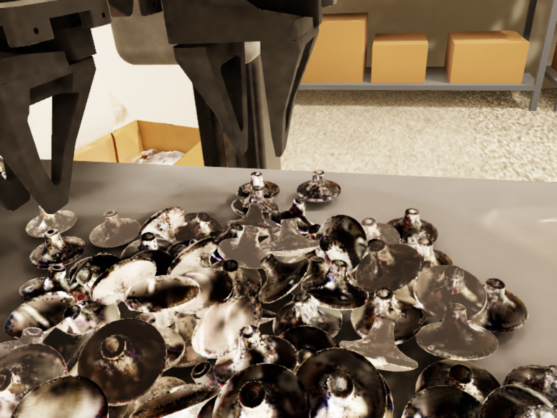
| range to pixel <448, 367> | 6.7 inches. |
| range to the knob at pixel <54, 251> | 10.0 inches. |
| range to pixel <201, 346> | 6.7 inches. |
| range to pixel <272, 29> | 8.9 inches. |
| range to pixel <443, 361> | 6.8 inches. |
| range to pixel <237, 331> | 6.6 inches. |
| depth at pixel <292, 279> | 8.1 inches. |
